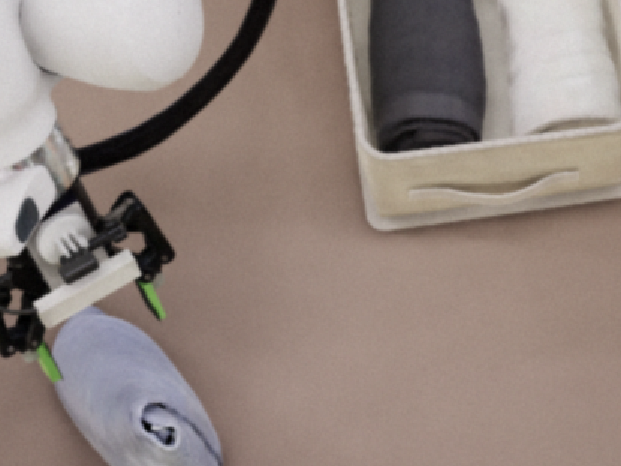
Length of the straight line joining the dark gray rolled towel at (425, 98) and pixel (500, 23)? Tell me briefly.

About 0.5 feet, straight-line.

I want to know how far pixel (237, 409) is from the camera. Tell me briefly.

The camera is 11.7 feet from pixel (237, 409).

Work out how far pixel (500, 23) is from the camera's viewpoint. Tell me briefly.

Looks like 12.0 feet.

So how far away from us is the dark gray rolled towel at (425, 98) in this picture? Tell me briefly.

Approximately 11.7 feet.

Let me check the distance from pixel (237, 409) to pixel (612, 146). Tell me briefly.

About 1.2 feet apart.

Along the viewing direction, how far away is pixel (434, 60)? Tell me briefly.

11.7 feet.

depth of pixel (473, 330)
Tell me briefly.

Depth: 11.7 feet.

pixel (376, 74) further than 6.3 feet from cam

Yep

